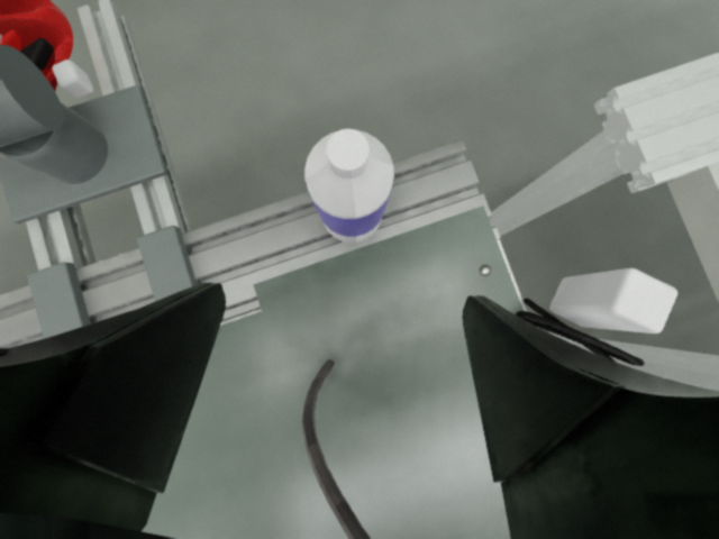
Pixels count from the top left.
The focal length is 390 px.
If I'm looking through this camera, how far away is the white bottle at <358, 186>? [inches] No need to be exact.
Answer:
That's 8 inches.
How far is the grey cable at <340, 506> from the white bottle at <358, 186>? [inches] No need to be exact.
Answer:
Looks like 6 inches.
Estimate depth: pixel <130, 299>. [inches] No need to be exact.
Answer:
The depth is 13 inches.
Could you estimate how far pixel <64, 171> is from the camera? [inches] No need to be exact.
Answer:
Maybe 12 inches.
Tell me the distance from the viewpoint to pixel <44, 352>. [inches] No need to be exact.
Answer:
Somewhere near 3 inches.
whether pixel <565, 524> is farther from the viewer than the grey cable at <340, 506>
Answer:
No
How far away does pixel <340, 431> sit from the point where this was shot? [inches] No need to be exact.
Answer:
Roughly 12 inches.
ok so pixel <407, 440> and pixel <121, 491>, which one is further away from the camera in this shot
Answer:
Pixel <407, 440>.
